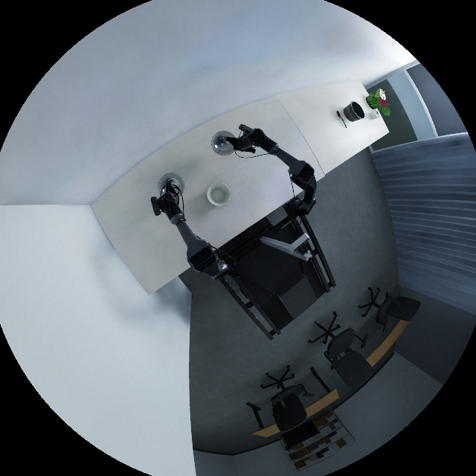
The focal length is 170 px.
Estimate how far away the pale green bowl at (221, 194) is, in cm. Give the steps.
Real size ≈ 13.4 cm
Opposite edges: (218, 182), (218, 206)
Size in the image = 206 - 182 = 24 px
Depth = focal length × real size / size in the image = 170 × 13.4 / 24 = 94.9 cm
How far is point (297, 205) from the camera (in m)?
0.97
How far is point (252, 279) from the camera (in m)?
1.11
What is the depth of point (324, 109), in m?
1.05
